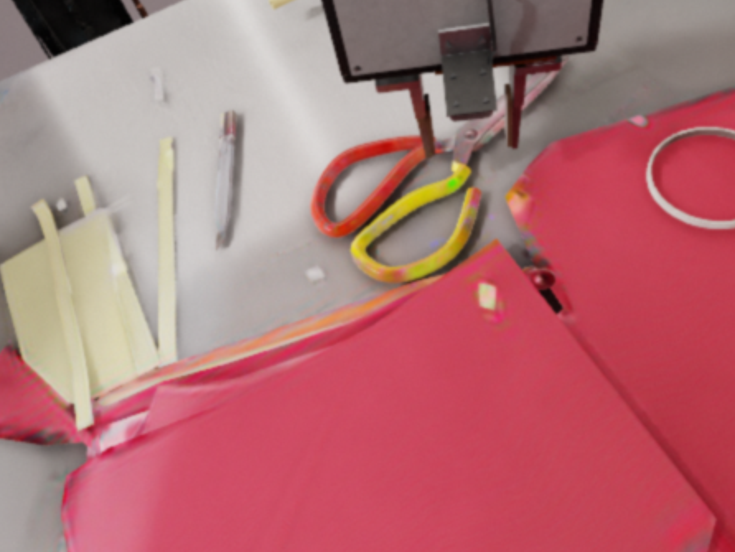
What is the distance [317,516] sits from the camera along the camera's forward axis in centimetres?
43.8

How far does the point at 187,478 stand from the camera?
1.512 feet

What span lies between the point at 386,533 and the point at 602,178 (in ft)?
0.930

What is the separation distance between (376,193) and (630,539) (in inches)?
10.96

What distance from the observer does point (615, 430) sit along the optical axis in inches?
17.05

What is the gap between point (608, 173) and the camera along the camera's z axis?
52.7 cm

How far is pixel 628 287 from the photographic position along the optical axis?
0.484m

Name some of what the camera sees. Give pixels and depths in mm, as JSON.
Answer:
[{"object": "scissors", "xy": [485, 130], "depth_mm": 560}, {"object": "yellow paper sheet", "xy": [96, 310], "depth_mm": 546}, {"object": "narrow yellow paper strip", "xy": [170, 343], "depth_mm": 523}, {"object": "craft knife", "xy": [226, 127], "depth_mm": 608}]

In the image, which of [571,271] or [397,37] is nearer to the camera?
[397,37]

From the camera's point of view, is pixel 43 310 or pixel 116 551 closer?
pixel 116 551

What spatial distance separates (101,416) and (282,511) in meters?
0.147

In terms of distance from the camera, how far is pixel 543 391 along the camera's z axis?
1.479 ft

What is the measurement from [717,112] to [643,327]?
18.4cm

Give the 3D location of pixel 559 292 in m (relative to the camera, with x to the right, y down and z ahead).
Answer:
(0.126, 0.010, 0.489)

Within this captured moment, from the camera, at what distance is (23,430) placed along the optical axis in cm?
50.6

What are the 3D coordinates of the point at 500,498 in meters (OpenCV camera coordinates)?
(0.075, 0.125, 0.426)

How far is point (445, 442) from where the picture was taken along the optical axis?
0.446 meters

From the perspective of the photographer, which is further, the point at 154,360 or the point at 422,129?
the point at 154,360
